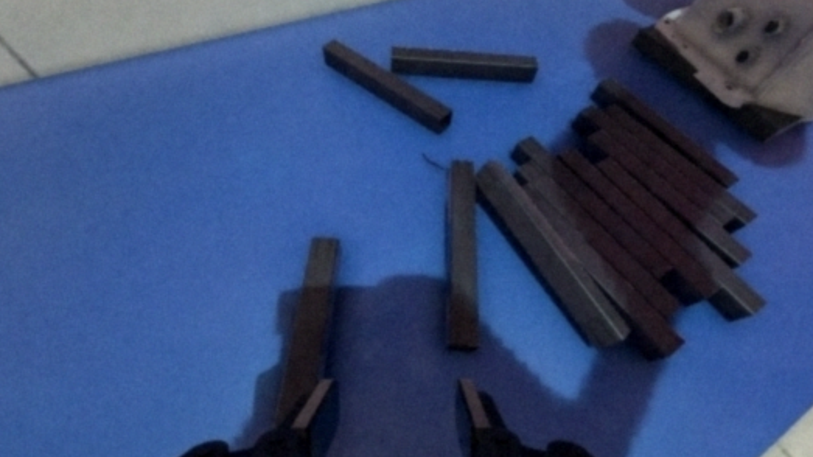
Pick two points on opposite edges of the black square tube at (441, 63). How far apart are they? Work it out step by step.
Real size ≈ 16.9 cm
Opposite edges: (390, 60), (537, 70)
Apparent size = √((537 − 390)² + (70 − 60)²) = 147 px
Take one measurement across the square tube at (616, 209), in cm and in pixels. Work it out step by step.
Real size ≈ 16.8 cm
Opposite edges: (560, 154), (706, 299)
Apparent size = √((706 − 560)² + (299 − 154)²) = 206 px
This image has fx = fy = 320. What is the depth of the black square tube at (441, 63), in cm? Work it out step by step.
Depth = focal length × real size / apparent size = 320 × 16.9 / 147 = 36.8 cm
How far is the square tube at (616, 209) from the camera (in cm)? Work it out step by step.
Depth = focal length × real size / apparent size = 320 × 16.8 / 206 = 26.1 cm
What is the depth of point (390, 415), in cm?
21.6
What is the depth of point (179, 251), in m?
0.260
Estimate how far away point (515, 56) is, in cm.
37.1
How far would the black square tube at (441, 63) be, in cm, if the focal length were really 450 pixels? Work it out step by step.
Depth = focal length × real size / apparent size = 450 × 16.9 / 147 = 51.7 cm
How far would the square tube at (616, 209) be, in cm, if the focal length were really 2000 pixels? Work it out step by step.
Depth = focal length × real size / apparent size = 2000 × 16.8 / 206 = 163.1 cm
